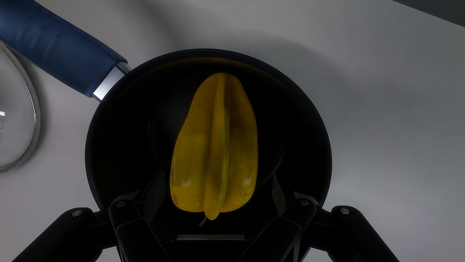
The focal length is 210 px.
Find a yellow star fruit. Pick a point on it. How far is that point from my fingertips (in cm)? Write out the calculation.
Where the fingertips would meet: pixel (219, 175), depth ~ 16.8 cm
Yellow star fruit: pixel (220, 156), depth ~ 15.6 cm
Ahead = object depth - fingertip depth = 15.6 - 16.8 = -1.2 cm
Right of the fingertips ~ 0.1 cm
Down from the fingertips ~ -1.6 cm
Total distance = sqrt(ahead**2 + right**2 + down**2) = sqrt((-1.2)**2 + 0.1**2 + (-1.6)**2) = 2.0 cm
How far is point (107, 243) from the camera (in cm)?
10.7
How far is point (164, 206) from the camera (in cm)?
21.2
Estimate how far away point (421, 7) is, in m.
0.87
